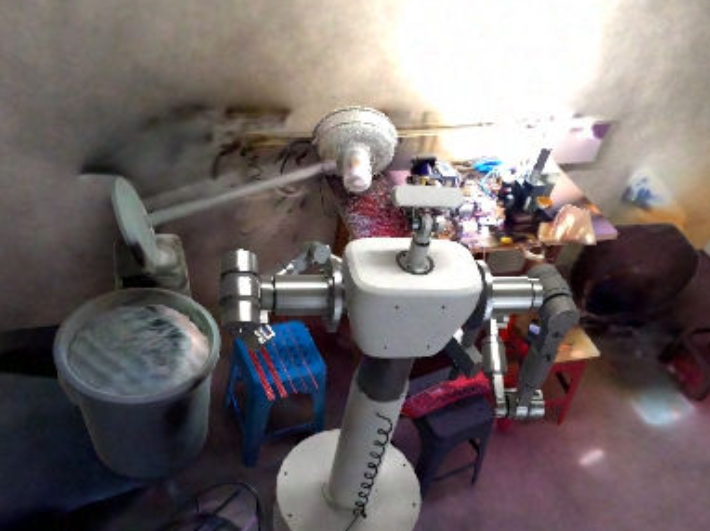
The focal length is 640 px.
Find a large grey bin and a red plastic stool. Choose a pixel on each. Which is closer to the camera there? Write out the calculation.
Large grey bin: pixel (155, 388), depth ~ 211.1 cm
Red plastic stool: pixel (558, 368), depth ~ 266.4 cm
Compare the depths: 211.1 < 266.4
Closer: large grey bin
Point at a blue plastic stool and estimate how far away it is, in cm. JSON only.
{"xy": [251, 431], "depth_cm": 239.2}
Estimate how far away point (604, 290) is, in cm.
330.9
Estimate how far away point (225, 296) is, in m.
1.417
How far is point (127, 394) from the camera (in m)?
2.074
